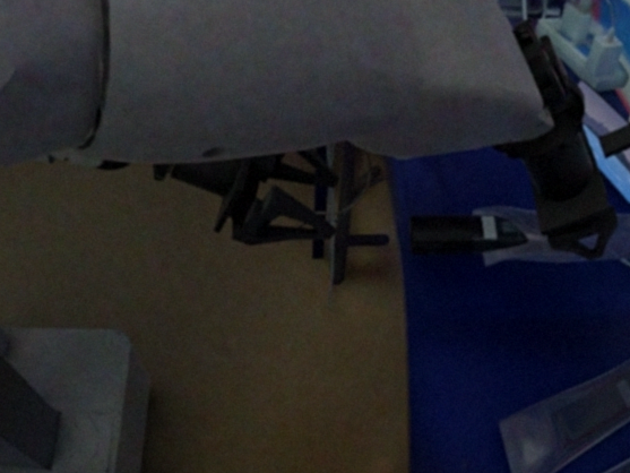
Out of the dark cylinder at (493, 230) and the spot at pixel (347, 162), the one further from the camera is the spot at pixel (347, 162).
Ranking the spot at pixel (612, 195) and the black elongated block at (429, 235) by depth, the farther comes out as the spot at pixel (612, 195).
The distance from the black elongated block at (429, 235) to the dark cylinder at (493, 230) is seven centimetres.
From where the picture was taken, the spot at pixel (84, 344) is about one hundred two centimetres away.
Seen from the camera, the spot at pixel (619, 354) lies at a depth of fifty centimetres.
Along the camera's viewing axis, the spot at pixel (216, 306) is one hundred thirty-eight centimetres out.
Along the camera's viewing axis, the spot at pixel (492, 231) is fifty-two centimetres out.
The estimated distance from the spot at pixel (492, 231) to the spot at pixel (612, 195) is twenty-four centimetres.
